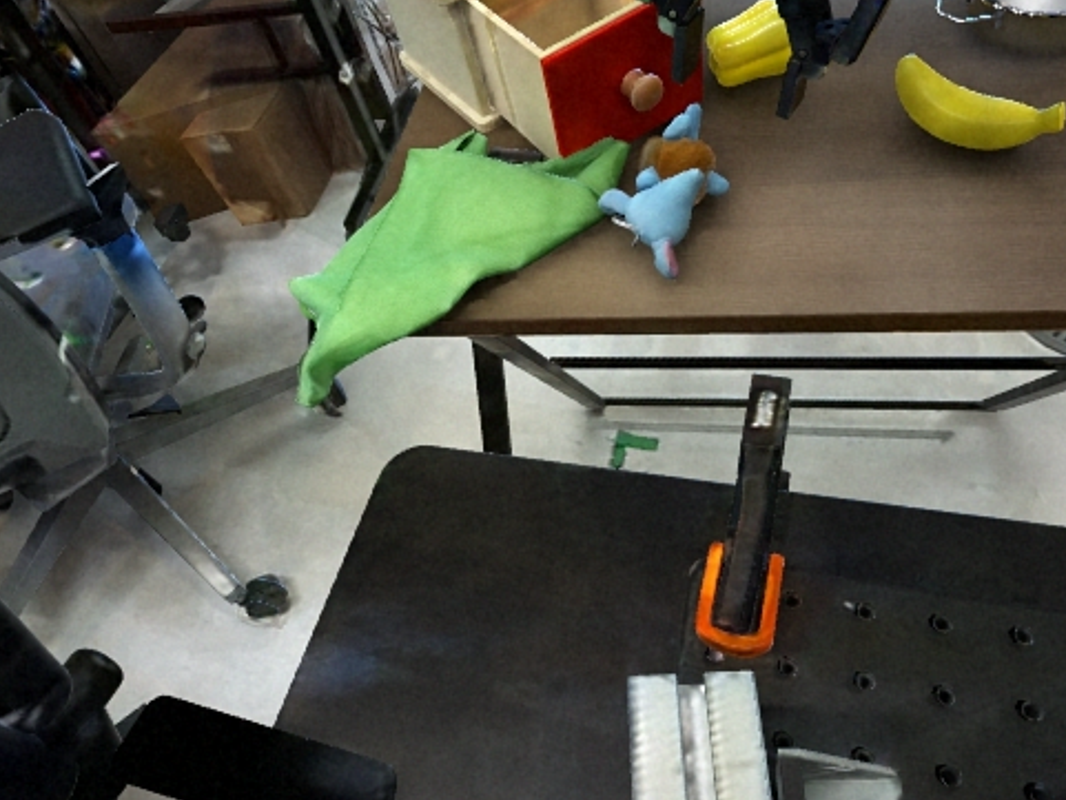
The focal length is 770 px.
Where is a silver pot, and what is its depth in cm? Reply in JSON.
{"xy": [989, 27], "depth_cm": 51.8}
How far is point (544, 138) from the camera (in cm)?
51.9
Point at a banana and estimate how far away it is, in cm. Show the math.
Pixel: (931, 98)
Edges: (895, 87), (1039, 133)
Span in the image = sqrt((1039 - 895)**2 + (133 - 87)**2) = 151 px
Physical span ~ 8.4 cm
Distance from the camera = focal length * physical span / span in the image = 770 * 8.4 / 151 = 42.8 cm
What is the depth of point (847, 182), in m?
0.472
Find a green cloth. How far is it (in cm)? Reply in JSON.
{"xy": [453, 196], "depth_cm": 50.3}
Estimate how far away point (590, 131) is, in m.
0.503
